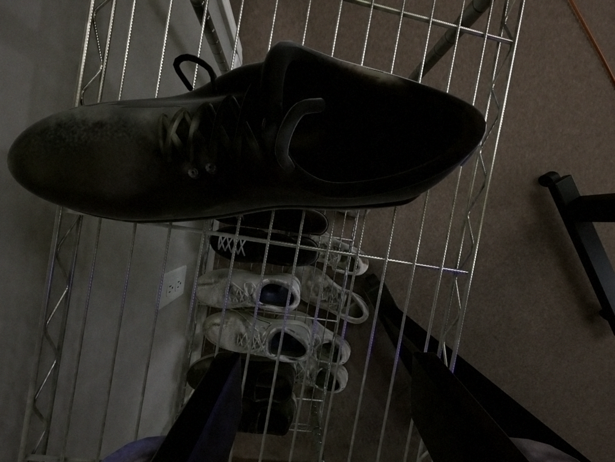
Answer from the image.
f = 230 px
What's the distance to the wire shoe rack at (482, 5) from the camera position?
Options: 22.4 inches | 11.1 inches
11.1 inches
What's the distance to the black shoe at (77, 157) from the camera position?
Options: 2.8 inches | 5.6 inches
5.6 inches
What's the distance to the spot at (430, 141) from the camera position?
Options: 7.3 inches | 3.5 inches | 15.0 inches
7.3 inches
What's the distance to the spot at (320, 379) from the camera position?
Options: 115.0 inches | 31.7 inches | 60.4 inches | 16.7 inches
31.7 inches
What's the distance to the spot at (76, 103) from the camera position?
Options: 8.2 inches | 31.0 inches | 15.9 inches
8.2 inches
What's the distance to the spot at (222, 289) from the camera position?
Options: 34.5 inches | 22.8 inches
22.8 inches
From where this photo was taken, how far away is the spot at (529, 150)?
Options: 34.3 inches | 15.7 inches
34.3 inches
